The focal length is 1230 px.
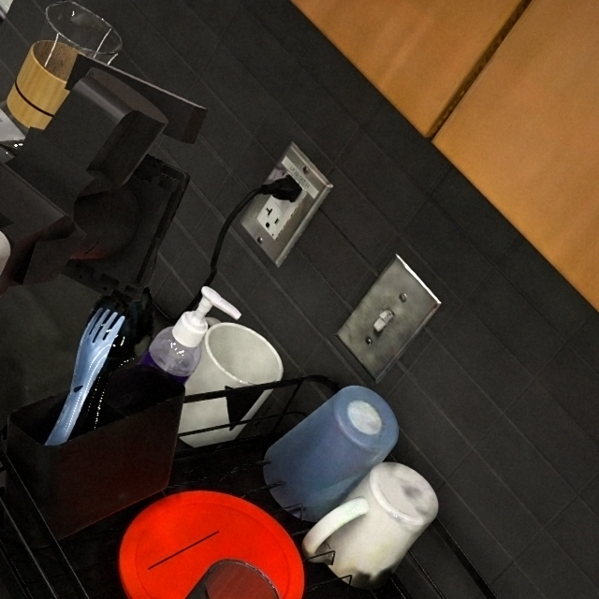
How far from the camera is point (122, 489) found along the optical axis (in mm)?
1006

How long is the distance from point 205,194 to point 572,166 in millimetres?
648

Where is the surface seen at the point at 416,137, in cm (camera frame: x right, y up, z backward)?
(10.9, 15.1, -114.3)

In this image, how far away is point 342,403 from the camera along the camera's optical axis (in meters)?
1.117

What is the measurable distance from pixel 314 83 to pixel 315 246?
0.530 feet

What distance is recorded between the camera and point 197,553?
3.404ft

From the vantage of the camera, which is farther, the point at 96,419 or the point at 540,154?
the point at 96,419

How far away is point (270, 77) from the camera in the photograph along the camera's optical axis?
48.94 inches

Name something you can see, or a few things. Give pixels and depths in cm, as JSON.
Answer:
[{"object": "dish rack", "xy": [67, 566], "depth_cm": 88.7}, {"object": "white cup", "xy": [403, 501], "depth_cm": 110.9}, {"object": "blue plastic fork", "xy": [86, 370], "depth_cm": 99.5}]

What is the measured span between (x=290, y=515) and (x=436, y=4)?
1.990 ft

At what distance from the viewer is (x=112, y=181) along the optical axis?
2.451 ft

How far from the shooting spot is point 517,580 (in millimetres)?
1138

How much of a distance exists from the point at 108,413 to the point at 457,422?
1.129 ft

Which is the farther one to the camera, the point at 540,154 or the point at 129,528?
the point at 129,528

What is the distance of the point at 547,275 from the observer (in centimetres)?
107.6

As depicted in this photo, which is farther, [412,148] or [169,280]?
[169,280]

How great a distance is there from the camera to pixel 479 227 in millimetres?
1113

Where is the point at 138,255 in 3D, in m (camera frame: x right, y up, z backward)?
(-0.111, 0.031, -0.842)
